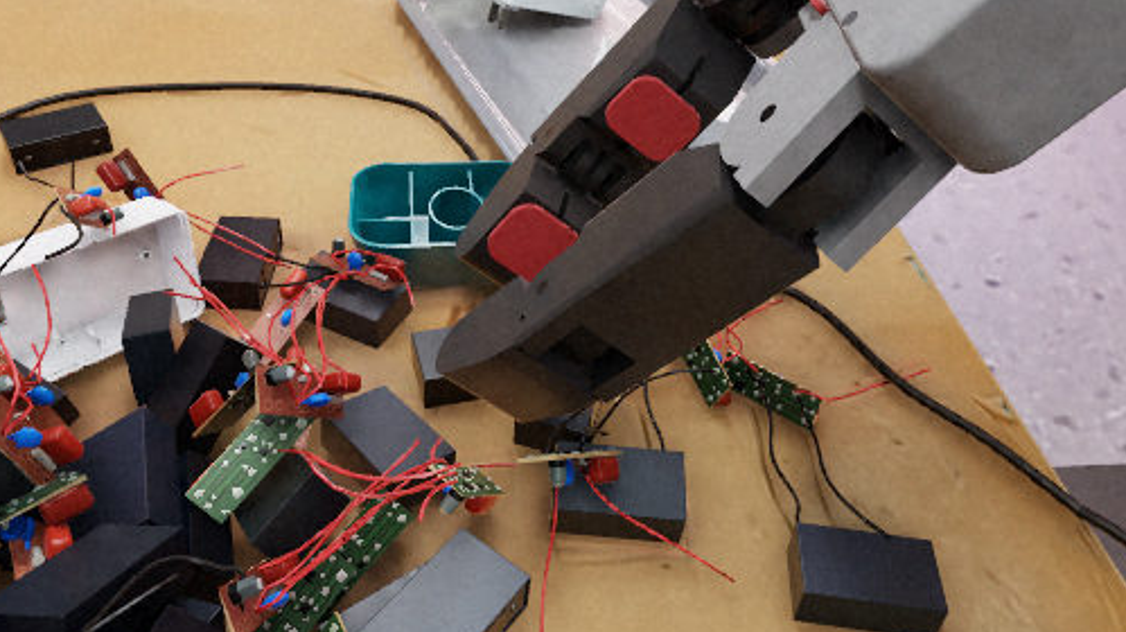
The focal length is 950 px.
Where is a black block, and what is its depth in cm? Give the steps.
Position in the image: (908, 592)
Edges: (788, 570), (942, 591)
Size in the image = sqrt((942 - 788)**2 + (591 - 570)**2) = 155 px
Physical size ~ 5.0 cm
Distance = focal length * physical size / size in the image = 950 * 5.0 / 155 = 30.6 cm
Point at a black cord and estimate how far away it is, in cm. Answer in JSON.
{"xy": [836, 323], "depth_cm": 44.3}
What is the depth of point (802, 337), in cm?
44.0
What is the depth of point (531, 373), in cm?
31.4
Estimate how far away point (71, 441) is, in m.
0.295
